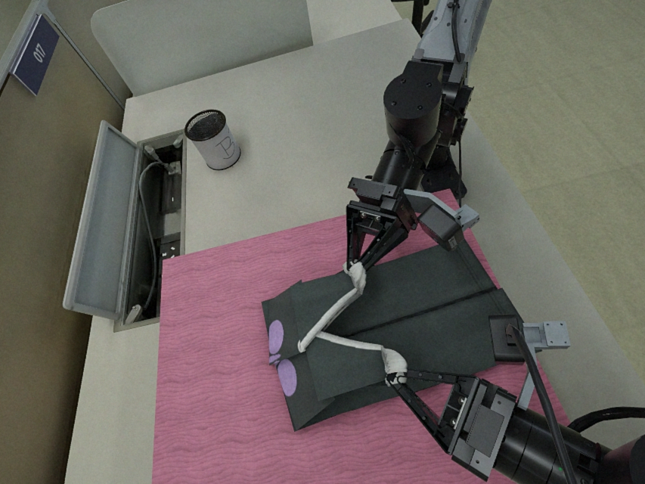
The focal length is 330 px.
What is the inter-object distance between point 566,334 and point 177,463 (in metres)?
0.425

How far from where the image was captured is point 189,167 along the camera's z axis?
772 millimetres

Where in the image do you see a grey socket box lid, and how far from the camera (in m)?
[97, 237], 0.626 m

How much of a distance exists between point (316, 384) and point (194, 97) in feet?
2.802

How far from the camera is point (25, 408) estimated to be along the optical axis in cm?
48.3

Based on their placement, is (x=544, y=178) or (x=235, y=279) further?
(x=544, y=178)

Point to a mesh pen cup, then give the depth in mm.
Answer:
(225, 152), 720 mm

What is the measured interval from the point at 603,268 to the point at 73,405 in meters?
1.645

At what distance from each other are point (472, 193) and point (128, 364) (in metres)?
0.688

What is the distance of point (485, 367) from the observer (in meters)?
0.390

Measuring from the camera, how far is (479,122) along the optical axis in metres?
1.703

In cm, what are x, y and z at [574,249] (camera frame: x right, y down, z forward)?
(95.0, 3.1, 133.5)

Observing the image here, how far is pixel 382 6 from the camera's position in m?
1.024

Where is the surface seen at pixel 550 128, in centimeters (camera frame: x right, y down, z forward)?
(105.2, -52.6, 162.7)

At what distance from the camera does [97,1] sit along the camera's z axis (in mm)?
973

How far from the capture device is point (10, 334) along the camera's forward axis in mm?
487

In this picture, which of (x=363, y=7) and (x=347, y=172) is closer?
(x=347, y=172)

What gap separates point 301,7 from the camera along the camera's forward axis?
0.847 meters

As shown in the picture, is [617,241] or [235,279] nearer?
[235,279]
